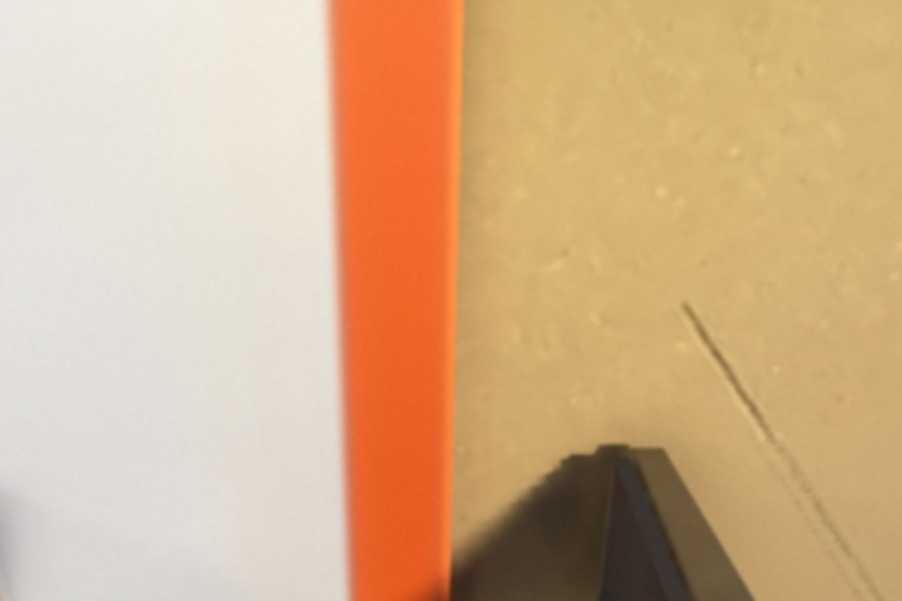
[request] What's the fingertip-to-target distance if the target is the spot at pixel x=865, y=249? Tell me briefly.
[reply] 0.079 meters from the fingertips.
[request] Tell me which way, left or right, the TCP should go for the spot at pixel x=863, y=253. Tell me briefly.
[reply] Right, as far as I can tell.
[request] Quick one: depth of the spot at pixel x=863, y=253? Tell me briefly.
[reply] It's roughly 0.109 meters from the lens.
